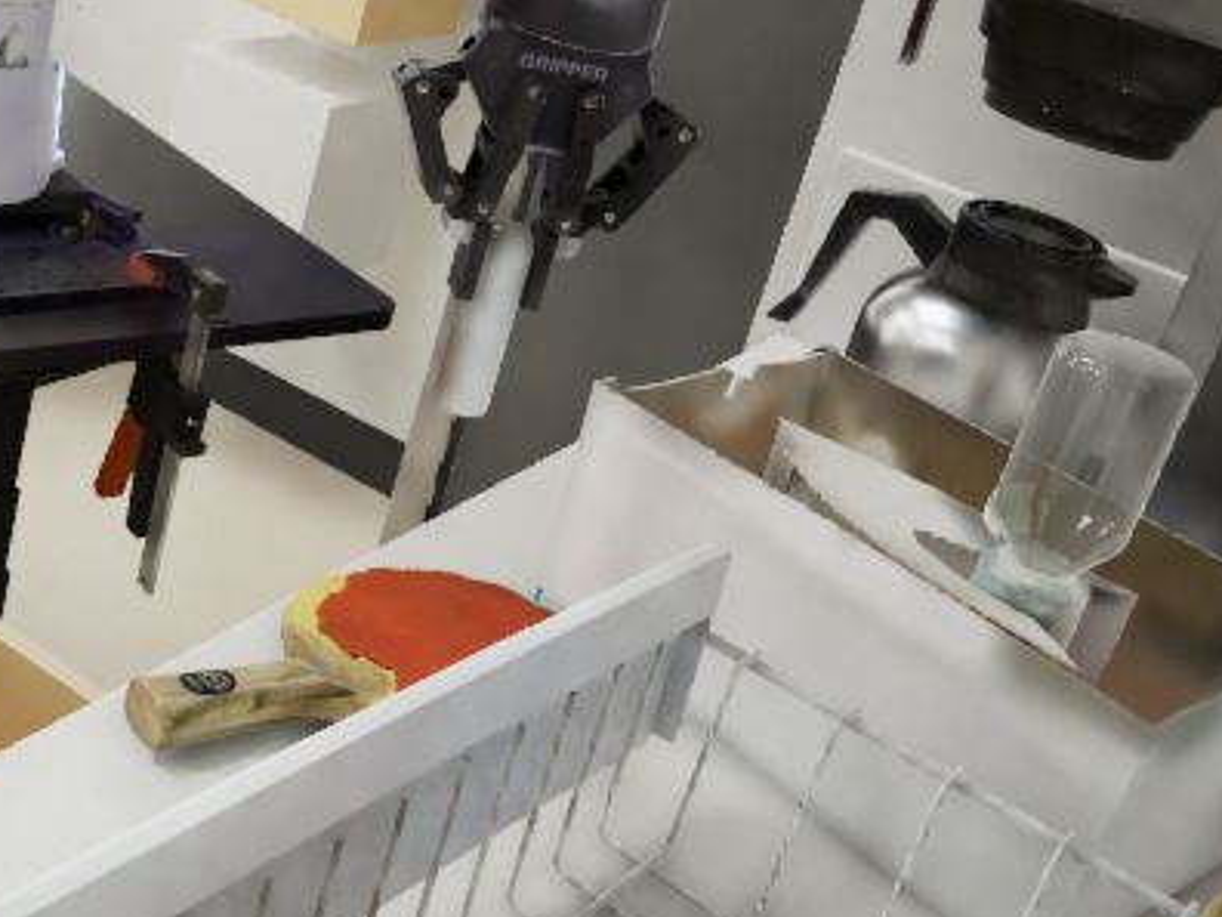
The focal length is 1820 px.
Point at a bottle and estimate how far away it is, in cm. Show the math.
Location: (1044, 517)
Edges: (1017, 610), (1138, 341)
Size in pixels = sqrt((1138 - 1017)**2 + (610 - 341)**2) = 295 px
Physical size ~ 12.8 cm
Depth = focal length * physical size / size in pixels = 1820 * 12.8 / 295 = 79.0 cm
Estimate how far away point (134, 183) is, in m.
1.494
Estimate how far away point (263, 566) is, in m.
2.611
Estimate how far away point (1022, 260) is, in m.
1.114
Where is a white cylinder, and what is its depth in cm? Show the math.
Location: (473, 319)
Edges: (456, 413), (512, 221)
Size in pixels = sqrt((512 - 456)**2 + (413 - 221)**2) = 200 px
Physical size ~ 9.2 cm
Depth = focal length * physical size / size in pixels = 1820 * 9.2 / 200 = 83.7 cm
